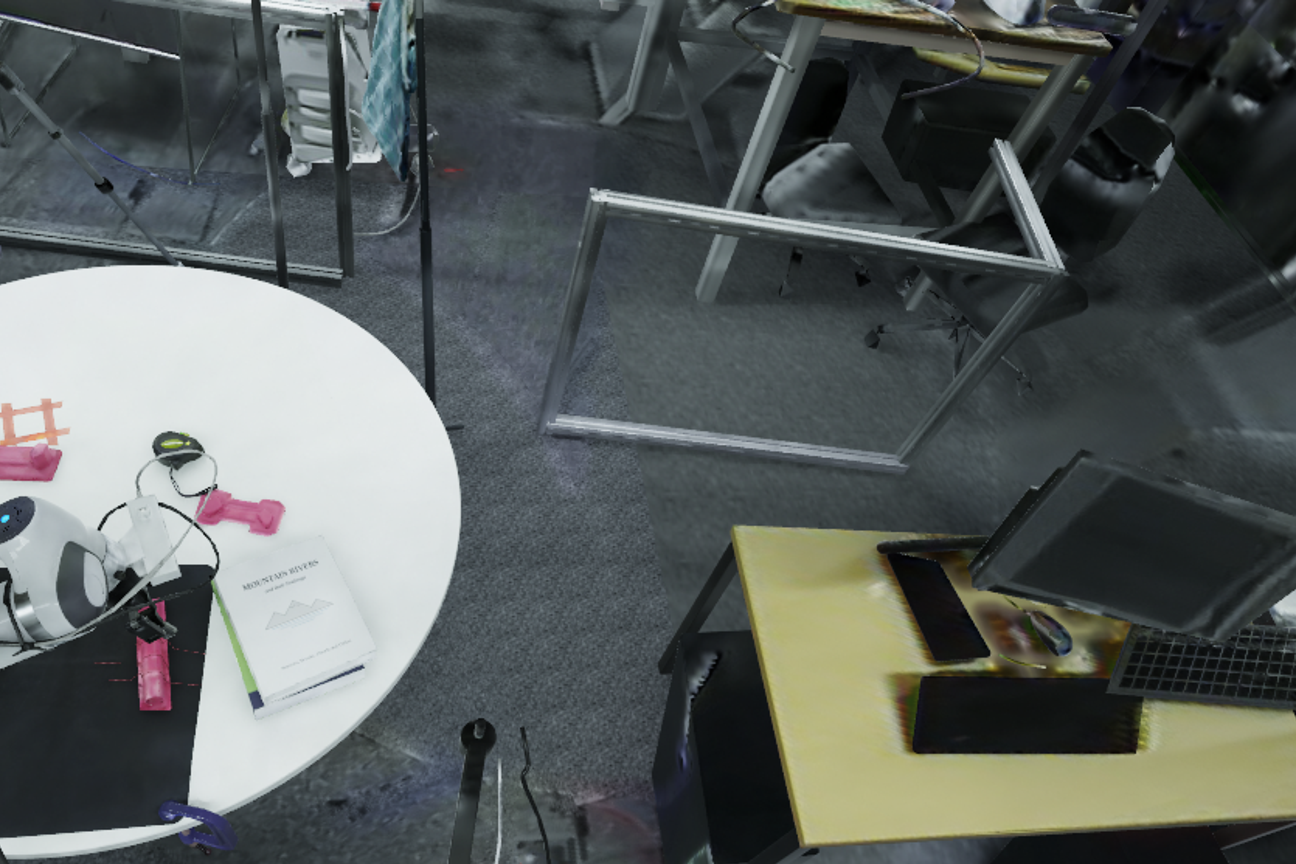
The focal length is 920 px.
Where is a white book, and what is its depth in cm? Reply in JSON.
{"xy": [297, 644], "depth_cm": 145.9}
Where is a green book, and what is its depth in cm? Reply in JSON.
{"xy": [325, 687], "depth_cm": 148.4}
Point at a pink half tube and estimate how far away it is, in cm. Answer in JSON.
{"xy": [155, 692], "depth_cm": 142.0}
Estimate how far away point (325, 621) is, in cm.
149.2
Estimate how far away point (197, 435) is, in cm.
174.6
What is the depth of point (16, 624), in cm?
106.3
